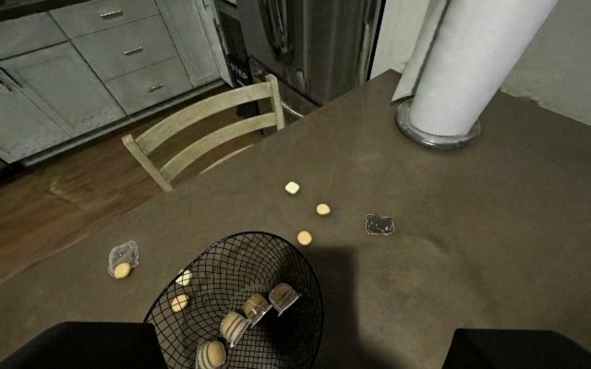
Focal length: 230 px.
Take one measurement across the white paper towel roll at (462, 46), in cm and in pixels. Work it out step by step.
True size ≈ 16.8 cm
Endpoints: (427, 23), (506, 76)
Apparent size = √((506 − 427)² + (76 − 23)²) = 95 px
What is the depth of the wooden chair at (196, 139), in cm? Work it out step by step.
True size ≈ 42.0 cm
Endpoints: (142, 166), (280, 100)
Apparent size = √((280 − 142)² + (166 − 100)²) = 153 px
Distance from the camera = focal length × true size ÷ apparent size = 230 × 42.0 ÷ 153 = 63.1 cm
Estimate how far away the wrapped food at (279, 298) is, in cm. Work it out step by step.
True size ≈ 3.5 cm
Endpoints: (272, 306), (291, 287)
Apparent size = √((291 − 272)² + (306 − 287)²) = 27 px
Distance from the camera = focal length × true size ÷ apparent size = 230 × 3.5 ÷ 27 = 29.8 cm
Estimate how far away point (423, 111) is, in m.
0.486
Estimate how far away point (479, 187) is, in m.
0.442
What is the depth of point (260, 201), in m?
0.453
